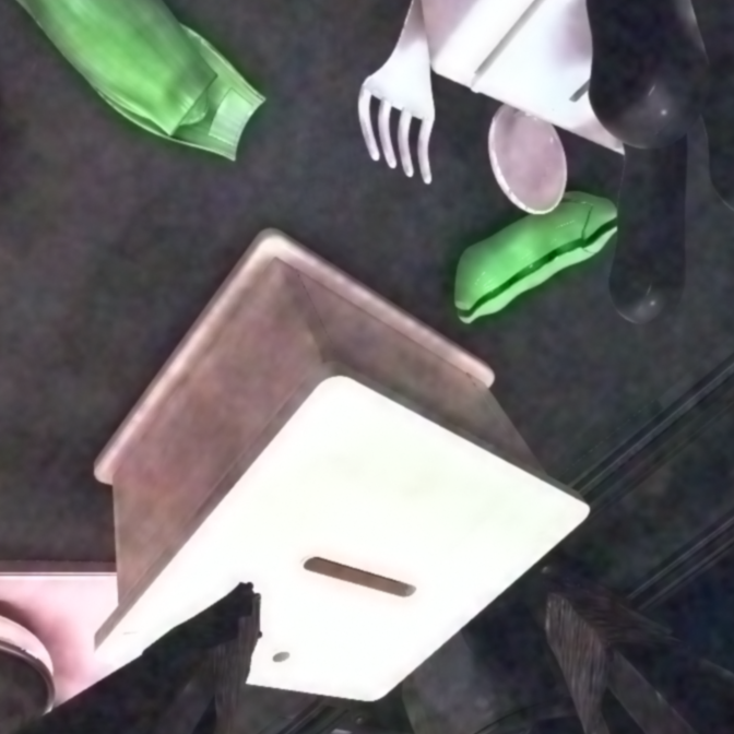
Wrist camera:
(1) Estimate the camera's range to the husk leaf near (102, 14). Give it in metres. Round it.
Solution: 0.22 metres
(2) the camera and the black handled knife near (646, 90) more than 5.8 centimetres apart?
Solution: Yep
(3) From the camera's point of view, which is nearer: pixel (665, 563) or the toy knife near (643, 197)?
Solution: The toy knife near (643, 197)
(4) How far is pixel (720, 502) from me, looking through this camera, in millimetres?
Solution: 537 millimetres
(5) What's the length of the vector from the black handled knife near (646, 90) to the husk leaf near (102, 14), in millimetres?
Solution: 174 millimetres
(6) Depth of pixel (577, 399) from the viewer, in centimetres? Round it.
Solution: 41 centimetres
